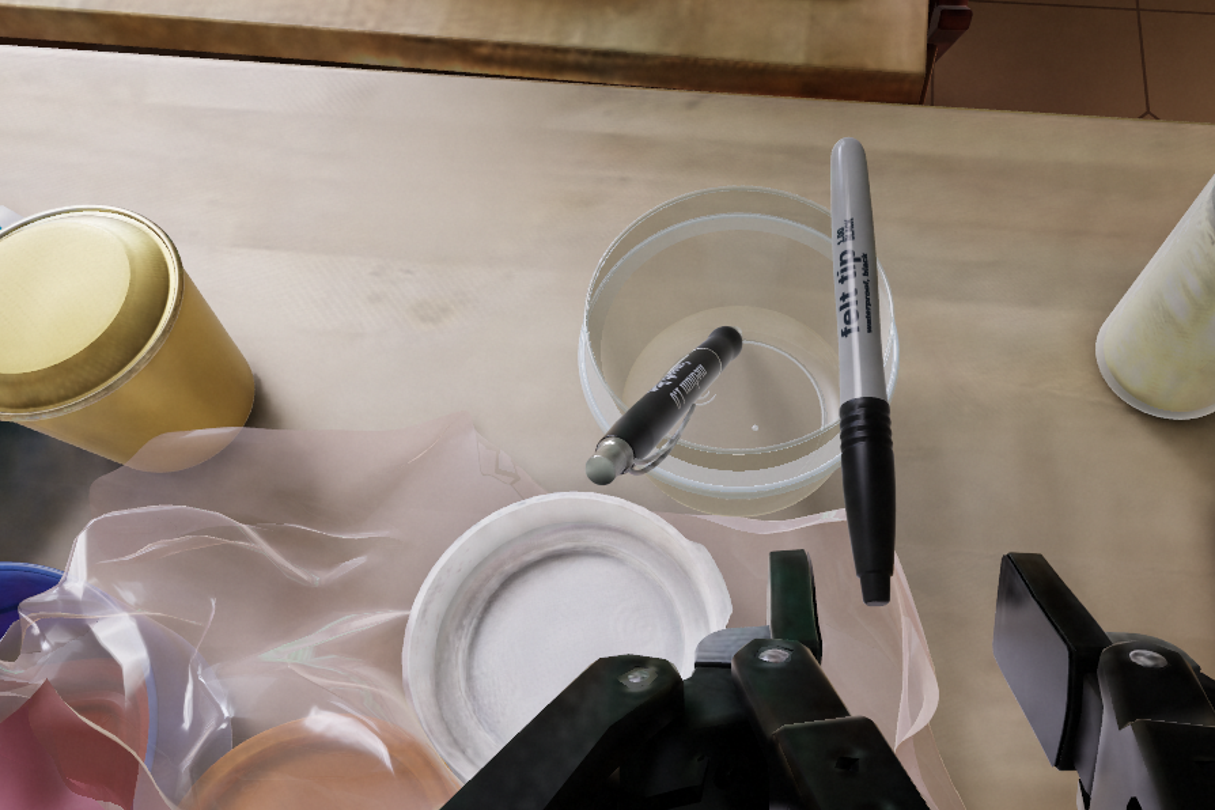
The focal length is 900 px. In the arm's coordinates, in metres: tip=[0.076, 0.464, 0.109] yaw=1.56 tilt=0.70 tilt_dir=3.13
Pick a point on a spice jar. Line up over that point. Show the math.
Spice jar: pixel (1161, 351)
Going straight down, the gripper lands at: (838, 684)
Error right in the image ≈ 0.101 m
Error up in the image ≈ 0.099 m
Image right, in the arm's axes = (cos(yaw), sin(yaw)) = (cos(1.56), sin(1.56)) = (0.011, 1.000)
Image up, in the arm's axes = (-sin(yaw), cos(yaw)) = (-1.000, 0.011)
Move = error right * image right + error up * image up = 0.101 * (0.011, 1.000) + 0.099 * (-1.000, 0.011) = (-0.098, 0.102) m
Target = tip + move = (0.076, 0.464) + (-0.098, 0.102) = (-0.022, 0.566) m
Length of the move = sqrt((-0.098)^2 + 0.102^2) = 0.141 m
Lined up before moving (within 0.02 m)? 0.141 >= 0.02, so no
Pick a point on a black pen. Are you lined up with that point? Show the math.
Black pen: pixel (658, 413)
Going straight down, the gripper lands at: (838, 684)
Error right in the image ≈ -0.049 m
Error up in the image ≈ 0.050 m
Image right, in the arm's axes = (cos(yaw), sin(yaw)) = (cos(1.56), sin(1.56)) = (0.011, 1.000)
Image up, in the arm's axes = (-sin(yaw), cos(yaw)) = (-1.000, 0.011)
Move = error right * image right + error up * image up = -0.049 * (0.011, 1.000) + 0.050 * (-1.000, 0.011) = (-0.051, -0.048) m
Target = tip + move = (0.076, 0.464) + (-0.051, -0.048) = (0.025, 0.416) m
Length of the move = sqrt((-0.051)^2 + (-0.048)^2) = 0.070 m
Lined up (within 0.02 m)? 0.070 >= 0.02, so no
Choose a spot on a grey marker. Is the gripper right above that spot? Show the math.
Grey marker: pixel (862, 329)
Going straight down, the gripper lands at: (838, 684)
Error right in the image ≈ 0.002 m
Error up in the image ≈ 0.080 m
Image right, in the arm's axes = (cos(yaw), sin(yaw)) = (cos(1.56), sin(1.56)) = (0.011, 1.000)
Image up, in the arm's axes = (-sin(yaw), cos(yaw)) = (-1.000, 0.011)
Move = error right * image right + error up * image up = 0.002 * (0.011, 1.000) + 0.080 * (-1.000, 0.011) = (-0.080, 0.003) m
Target = tip + move = (0.076, 0.464) + (-0.080, 0.003) = (-0.004, 0.467) m
Length of the move = sqrt((-0.080)^2 + 0.003^2) = 0.080 m
Lined up (within 0.02 m)? 0.080 >= 0.02, so no
